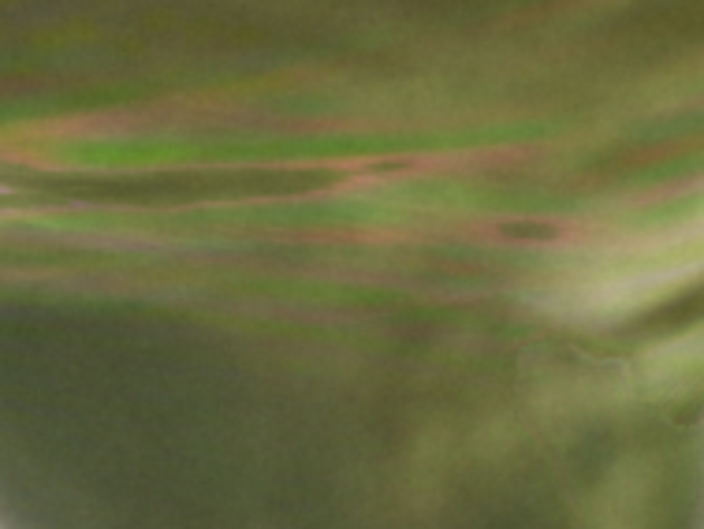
Of the two, the spot at (407,27) and the spot at (683,221), the one nearest the camera is the spot at (407,27).
A string stretched from the spot at (407,27) to the spot at (549,195) would measure 3.8 cm.
The spot at (348,378) lies at a distance from the spot at (251,393) of about 2.1 cm.
In camera coordinates, the spot at (251,393) has a depth of 20.1 cm.
Looking through the camera, the spot at (348,378) is about 19.8 cm away.
From the viewpoint of this photo, the spot at (489,411) is 21.3 cm away.
Depth-wise, of the spot at (549,195) and the spot at (184,288), the nearer is the spot at (549,195).
